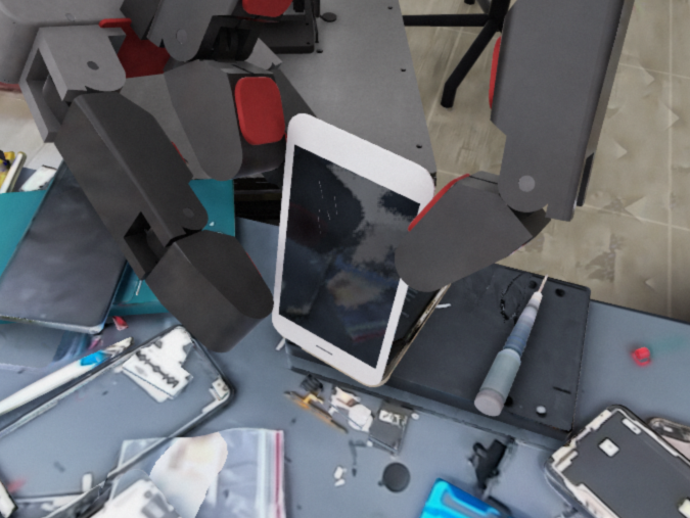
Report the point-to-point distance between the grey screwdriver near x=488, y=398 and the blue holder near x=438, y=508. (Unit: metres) 0.07m
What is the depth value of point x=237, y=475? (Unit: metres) 0.37m
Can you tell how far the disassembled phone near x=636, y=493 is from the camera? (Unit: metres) 0.37m
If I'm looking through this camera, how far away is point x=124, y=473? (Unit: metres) 0.37m
